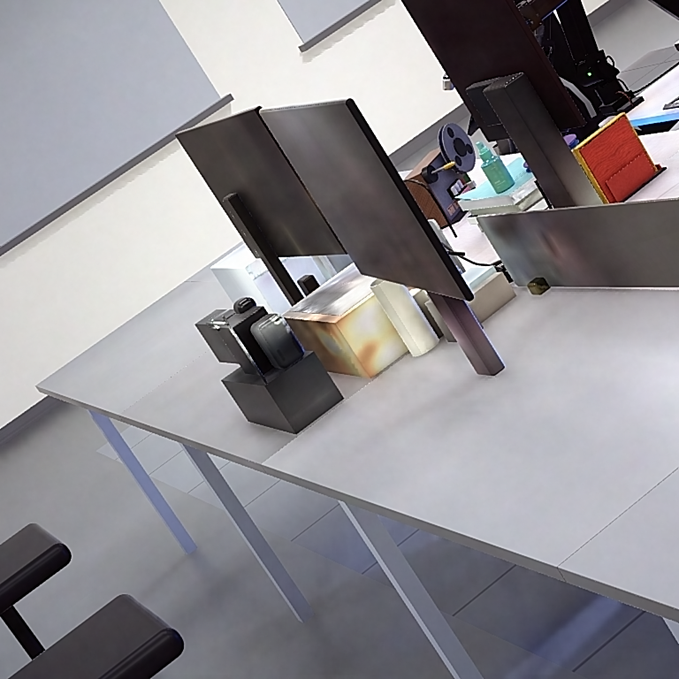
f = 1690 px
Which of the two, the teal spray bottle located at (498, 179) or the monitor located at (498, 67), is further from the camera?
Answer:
The teal spray bottle.
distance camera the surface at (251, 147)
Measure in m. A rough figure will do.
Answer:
Around 3.4 m.
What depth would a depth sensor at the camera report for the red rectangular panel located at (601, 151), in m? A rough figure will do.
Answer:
Around 3.4 m.
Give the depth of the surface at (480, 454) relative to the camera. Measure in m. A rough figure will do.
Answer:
Around 2.6 m.
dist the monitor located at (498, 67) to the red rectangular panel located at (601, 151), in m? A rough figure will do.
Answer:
Around 0.5 m.
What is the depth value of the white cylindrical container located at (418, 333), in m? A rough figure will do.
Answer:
Around 3.2 m.
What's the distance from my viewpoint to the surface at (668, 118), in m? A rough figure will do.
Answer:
Around 3.9 m.
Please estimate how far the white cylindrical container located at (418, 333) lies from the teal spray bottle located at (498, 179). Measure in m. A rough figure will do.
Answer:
Around 0.5 m.
